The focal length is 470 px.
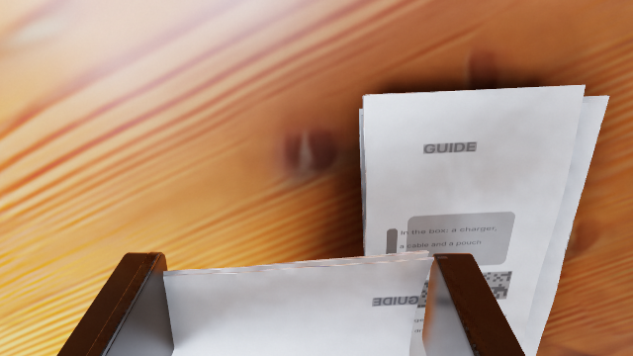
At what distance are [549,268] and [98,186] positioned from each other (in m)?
0.151

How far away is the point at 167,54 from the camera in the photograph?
0.434 feet

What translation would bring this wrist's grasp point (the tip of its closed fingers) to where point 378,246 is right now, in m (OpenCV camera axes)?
(0.022, -0.001, 0.045)

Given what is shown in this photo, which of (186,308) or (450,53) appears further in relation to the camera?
(450,53)

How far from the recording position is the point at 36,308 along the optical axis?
18.2 centimetres

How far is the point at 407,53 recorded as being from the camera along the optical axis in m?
0.133

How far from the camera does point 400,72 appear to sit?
0.135 m

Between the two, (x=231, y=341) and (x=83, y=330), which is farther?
(x=231, y=341)

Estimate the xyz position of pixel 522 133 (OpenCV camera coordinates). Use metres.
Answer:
(0.053, -0.011, 0.121)

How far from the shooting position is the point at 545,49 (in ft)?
0.434

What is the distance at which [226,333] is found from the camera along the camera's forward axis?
91mm

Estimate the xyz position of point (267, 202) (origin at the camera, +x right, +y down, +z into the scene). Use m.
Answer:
(-0.016, 0.008, 0.158)

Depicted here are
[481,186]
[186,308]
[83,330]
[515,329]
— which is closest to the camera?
[83,330]

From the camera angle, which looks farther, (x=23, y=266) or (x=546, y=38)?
(x=23, y=266)

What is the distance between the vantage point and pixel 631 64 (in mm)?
135

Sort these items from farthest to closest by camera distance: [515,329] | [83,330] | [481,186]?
[515,329], [481,186], [83,330]

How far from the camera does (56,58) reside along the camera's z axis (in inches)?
5.22

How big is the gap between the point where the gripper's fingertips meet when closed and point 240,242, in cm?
7.7

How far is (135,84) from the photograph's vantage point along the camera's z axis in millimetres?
137

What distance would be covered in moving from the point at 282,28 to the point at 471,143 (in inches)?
2.34

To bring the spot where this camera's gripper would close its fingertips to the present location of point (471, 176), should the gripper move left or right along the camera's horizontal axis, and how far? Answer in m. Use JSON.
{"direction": "right", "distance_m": 0.045}

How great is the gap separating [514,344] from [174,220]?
124 millimetres

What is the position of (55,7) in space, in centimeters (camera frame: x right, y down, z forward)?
(-7.0, -4.6, 12.5)

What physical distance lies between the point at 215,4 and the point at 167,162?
0.052 meters

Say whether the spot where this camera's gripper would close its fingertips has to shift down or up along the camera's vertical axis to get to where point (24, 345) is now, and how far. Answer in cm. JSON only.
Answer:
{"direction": "down", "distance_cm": 4.8}
